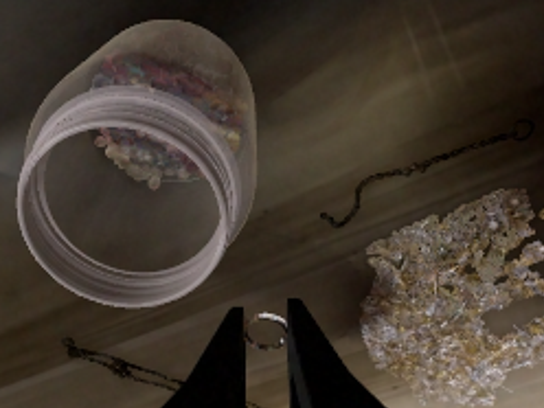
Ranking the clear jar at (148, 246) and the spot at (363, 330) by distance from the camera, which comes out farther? The spot at (363, 330).
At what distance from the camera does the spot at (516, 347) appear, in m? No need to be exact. 0.33 m.
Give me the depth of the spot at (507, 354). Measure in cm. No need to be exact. 33 cm.
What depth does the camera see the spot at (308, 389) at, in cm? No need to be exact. 7 cm.
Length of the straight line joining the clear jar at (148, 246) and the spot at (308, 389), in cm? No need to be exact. 14 cm.
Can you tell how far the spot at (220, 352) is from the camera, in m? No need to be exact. 0.09 m.
